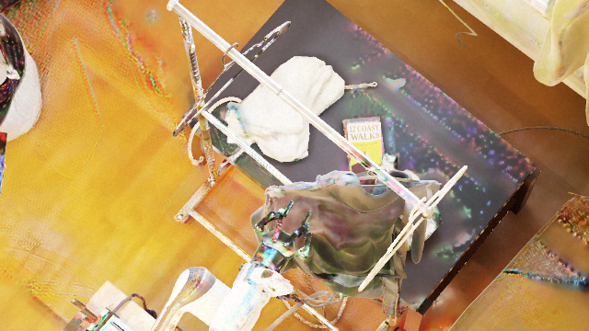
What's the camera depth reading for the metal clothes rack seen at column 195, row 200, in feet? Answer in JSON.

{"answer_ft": 19.2}

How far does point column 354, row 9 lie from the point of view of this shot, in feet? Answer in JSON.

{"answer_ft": 20.1}

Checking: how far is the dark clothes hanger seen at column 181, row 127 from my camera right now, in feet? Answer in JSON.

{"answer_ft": 14.8}

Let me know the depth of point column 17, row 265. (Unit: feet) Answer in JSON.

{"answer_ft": 19.4}

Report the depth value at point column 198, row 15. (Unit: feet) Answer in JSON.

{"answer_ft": 20.1}

